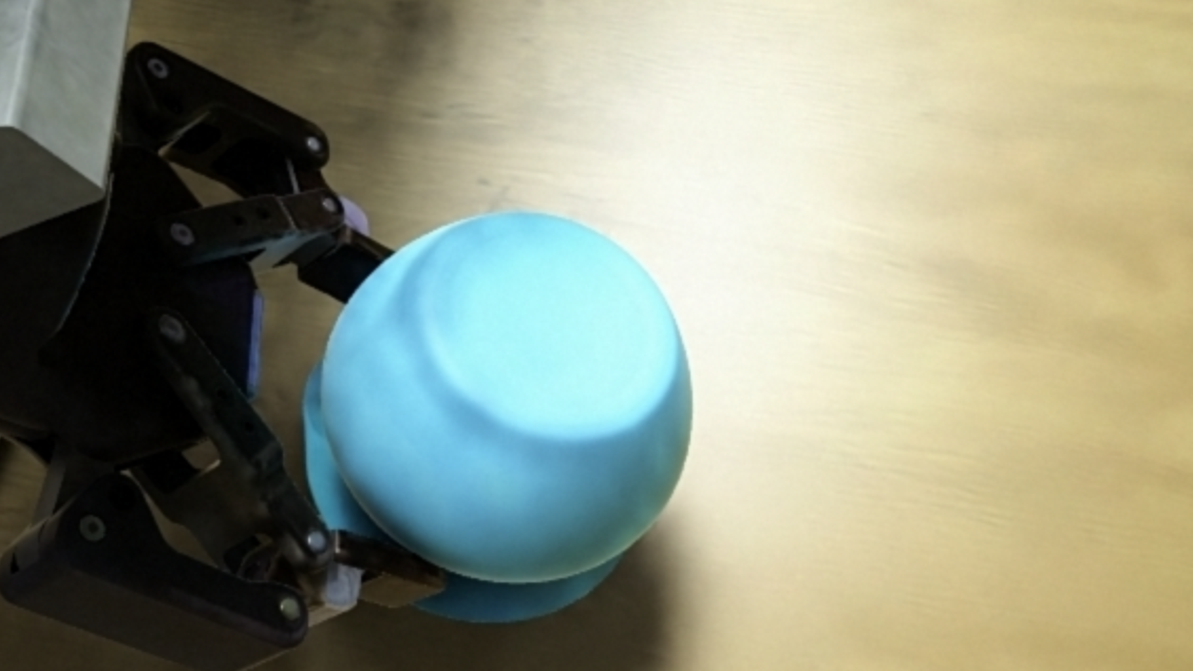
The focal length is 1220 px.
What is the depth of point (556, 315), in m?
0.297
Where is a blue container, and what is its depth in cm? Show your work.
Pixel: (512, 347)
Opposite edges: (361, 285), (639, 535)
Span in the image = √((639 - 361)² + (535 - 285)²) = 374 px
Physical span ≈ 9.4 cm
Distance from the camera = focal length × physical span / span in the image = 1220 × 9.4 / 374 = 30.7 cm
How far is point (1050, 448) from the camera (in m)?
0.407
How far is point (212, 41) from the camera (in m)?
0.474
